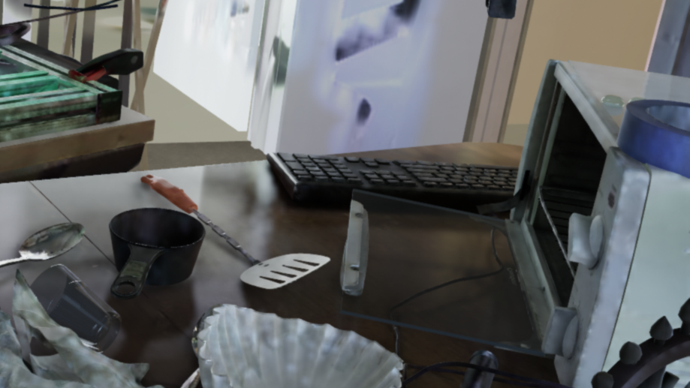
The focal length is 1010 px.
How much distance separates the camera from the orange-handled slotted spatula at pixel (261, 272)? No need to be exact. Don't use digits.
eighty-nine centimetres

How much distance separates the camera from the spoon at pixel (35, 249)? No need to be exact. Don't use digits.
eighty-eight centimetres

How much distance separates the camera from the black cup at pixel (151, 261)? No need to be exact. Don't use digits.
eighty-one centimetres

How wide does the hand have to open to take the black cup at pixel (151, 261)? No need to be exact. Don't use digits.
seven centimetres

